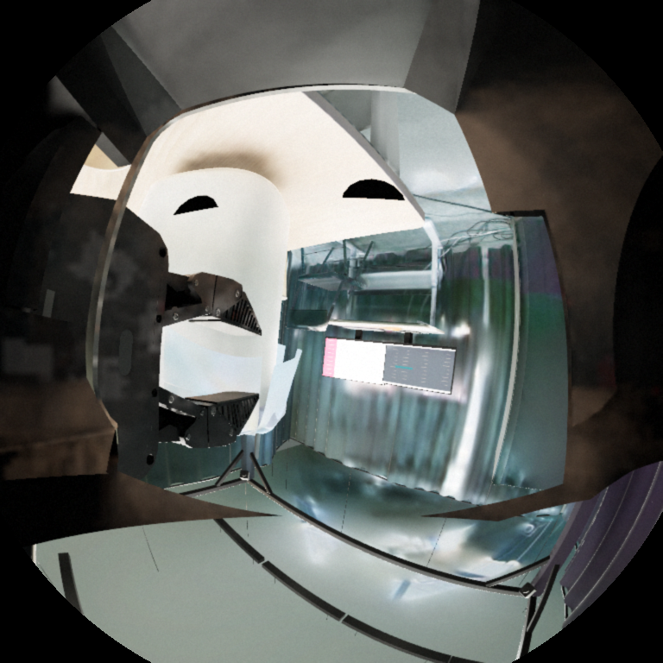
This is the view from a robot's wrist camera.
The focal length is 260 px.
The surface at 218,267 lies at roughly 19.6cm from the camera.
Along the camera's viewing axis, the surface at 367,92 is 35.3cm out.
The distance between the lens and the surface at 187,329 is 18.6cm.
